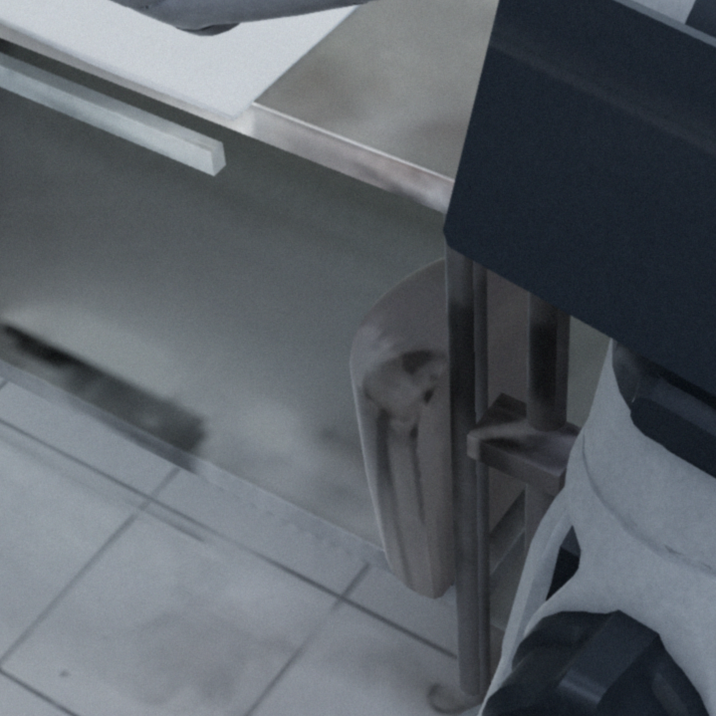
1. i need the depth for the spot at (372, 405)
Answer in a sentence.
The picture puts the spot at (372, 405) at a depth of 6.1 feet.
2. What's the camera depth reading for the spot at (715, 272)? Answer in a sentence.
Seen from the camera, the spot at (715, 272) lies at a depth of 3.1 feet.
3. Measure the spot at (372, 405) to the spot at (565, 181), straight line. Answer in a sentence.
The spot at (372, 405) and the spot at (565, 181) sit about 2.9 feet from each other.
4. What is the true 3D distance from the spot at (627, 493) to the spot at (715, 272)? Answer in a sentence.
From the spot at (627, 493) to the spot at (715, 272) it is 0.9 feet.
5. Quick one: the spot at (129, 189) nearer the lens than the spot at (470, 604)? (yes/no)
no
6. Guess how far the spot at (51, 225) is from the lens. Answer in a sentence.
The depth of the spot at (51, 225) is 8.3 feet.
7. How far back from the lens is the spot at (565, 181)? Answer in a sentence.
The camera sees the spot at (565, 181) at a depth of 3.3 feet.
